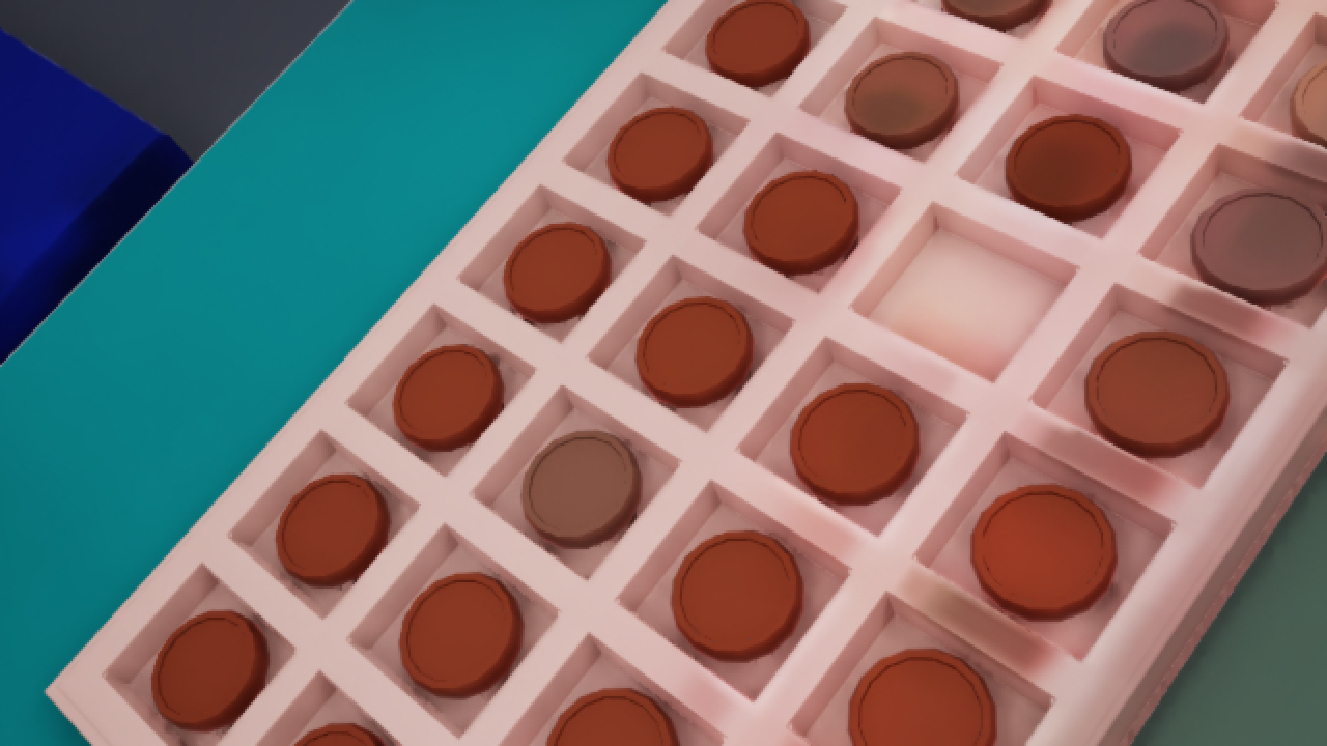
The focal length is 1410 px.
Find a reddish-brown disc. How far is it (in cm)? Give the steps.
Location: (1021, 533)
Opposite edges: (970, 552), (1117, 552)
Size in pixels = 1117 − 970 = 147 px
Actual size ≈ 4.5 cm
Depth = focal length × actual size ÷ size in pixels = 1410 × 4.5 ÷ 147 = 43.2 cm
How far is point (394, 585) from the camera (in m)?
0.506
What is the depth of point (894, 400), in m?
0.487
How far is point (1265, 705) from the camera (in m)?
0.424
